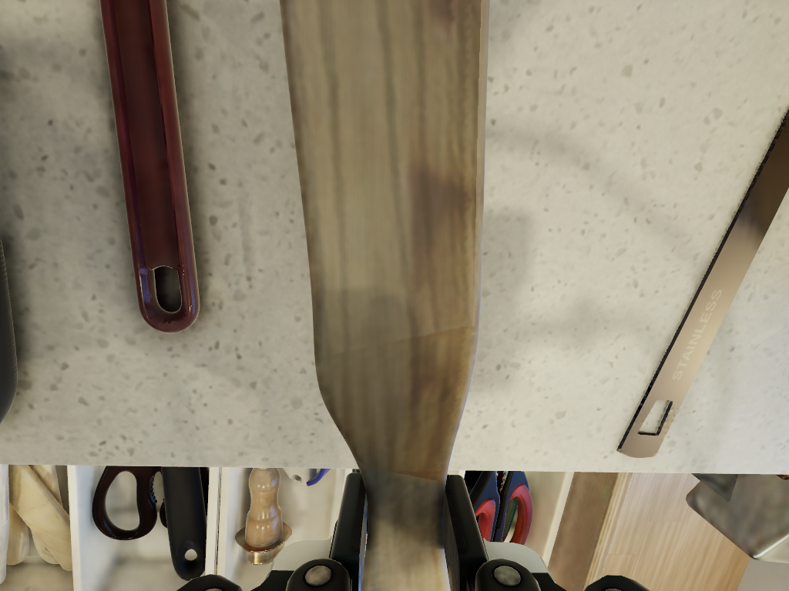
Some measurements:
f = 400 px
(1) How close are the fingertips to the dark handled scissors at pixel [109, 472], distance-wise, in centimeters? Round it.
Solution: 29 cm
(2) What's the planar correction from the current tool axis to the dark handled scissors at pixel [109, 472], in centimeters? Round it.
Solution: left: 22 cm; down: 8 cm
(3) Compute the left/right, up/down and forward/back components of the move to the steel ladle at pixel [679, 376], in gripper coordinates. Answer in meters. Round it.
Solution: right: 0.13 m; up: 0.02 m; forward: 0.07 m
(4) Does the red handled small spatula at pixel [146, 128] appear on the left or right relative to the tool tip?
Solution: left
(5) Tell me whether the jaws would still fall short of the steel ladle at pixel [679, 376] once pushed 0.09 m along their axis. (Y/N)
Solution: N
